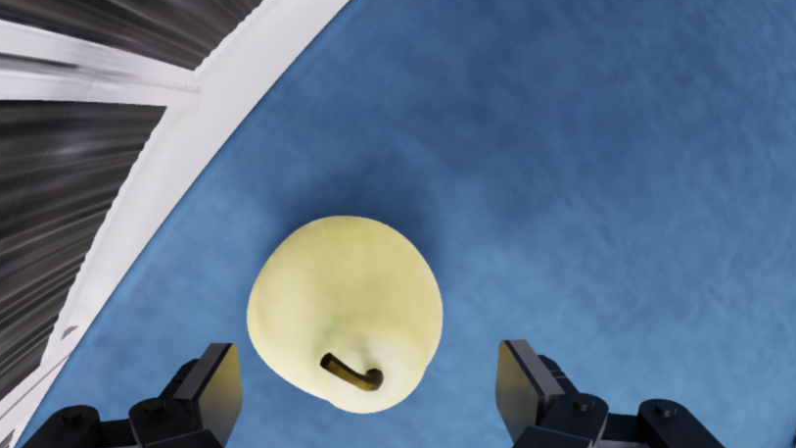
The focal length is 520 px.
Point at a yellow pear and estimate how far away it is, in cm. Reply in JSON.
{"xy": [366, 321], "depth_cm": 14.0}
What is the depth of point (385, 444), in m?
0.252
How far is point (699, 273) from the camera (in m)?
0.235
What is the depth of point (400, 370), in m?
0.137
